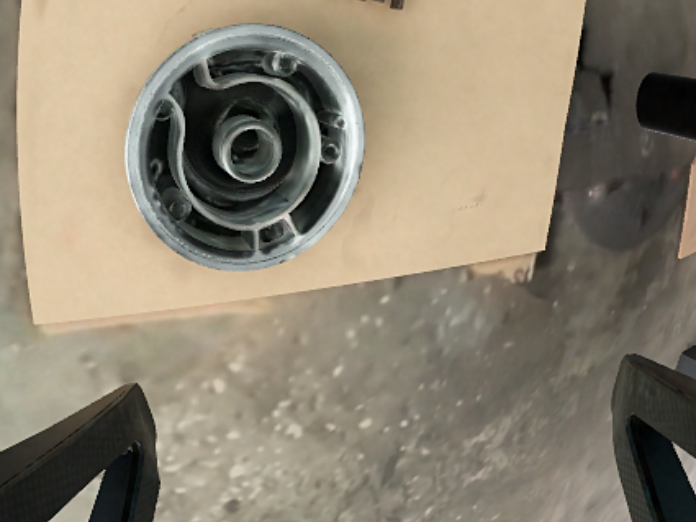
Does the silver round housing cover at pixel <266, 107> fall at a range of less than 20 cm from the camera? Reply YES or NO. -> NO.
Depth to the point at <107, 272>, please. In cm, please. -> Approximately 24.0 cm.
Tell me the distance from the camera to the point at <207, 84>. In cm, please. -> Approximately 20.1 cm.
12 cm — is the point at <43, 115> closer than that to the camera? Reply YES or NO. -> NO.
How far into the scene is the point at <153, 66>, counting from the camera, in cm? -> Approximately 21.6 cm.
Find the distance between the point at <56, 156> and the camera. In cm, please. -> Approximately 21.0 cm.
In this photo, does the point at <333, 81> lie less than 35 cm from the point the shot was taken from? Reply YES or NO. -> YES.
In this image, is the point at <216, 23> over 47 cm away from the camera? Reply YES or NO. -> NO.
